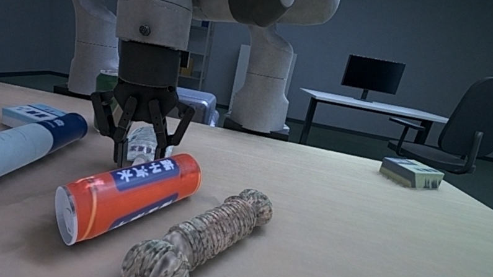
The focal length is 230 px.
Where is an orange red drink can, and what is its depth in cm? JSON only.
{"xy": [112, 204], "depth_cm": 20.1}
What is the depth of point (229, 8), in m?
0.286
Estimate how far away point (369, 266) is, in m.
0.235
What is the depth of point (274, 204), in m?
0.313
